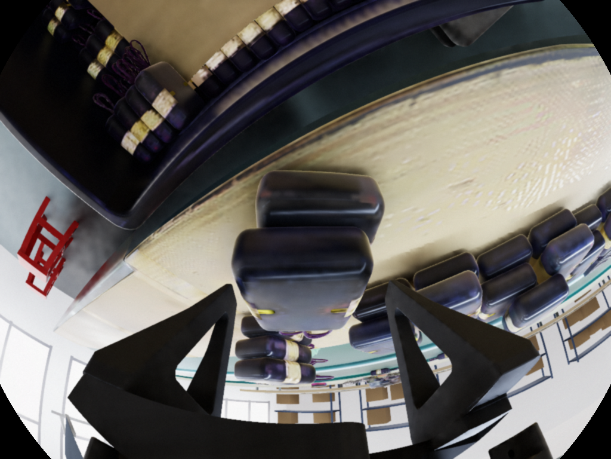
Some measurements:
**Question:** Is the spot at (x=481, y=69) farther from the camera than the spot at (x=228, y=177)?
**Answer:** No

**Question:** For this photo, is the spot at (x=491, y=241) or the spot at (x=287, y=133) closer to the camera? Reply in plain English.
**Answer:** Of the spot at (x=491, y=241) and the spot at (x=287, y=133), the shallower in depth is the spot at (x=491, y=241).

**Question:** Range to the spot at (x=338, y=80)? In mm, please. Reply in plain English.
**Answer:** From the lens, the spot at (x=338, y=80) is about 694 mm away.

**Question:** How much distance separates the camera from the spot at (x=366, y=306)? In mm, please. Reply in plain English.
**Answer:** In this image, the depth of the spot at (x=366, y=306) is roughly 193 mm.

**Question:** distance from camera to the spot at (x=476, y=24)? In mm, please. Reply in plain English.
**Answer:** The spot at (x=476, y=24) has a depth from the camera of 350 mm.

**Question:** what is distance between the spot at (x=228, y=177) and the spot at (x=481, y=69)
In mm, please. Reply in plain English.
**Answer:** The 3D distance between the spot at (x=228, y=177) and the spot at (x=481, y=69) comes to 162 mm.

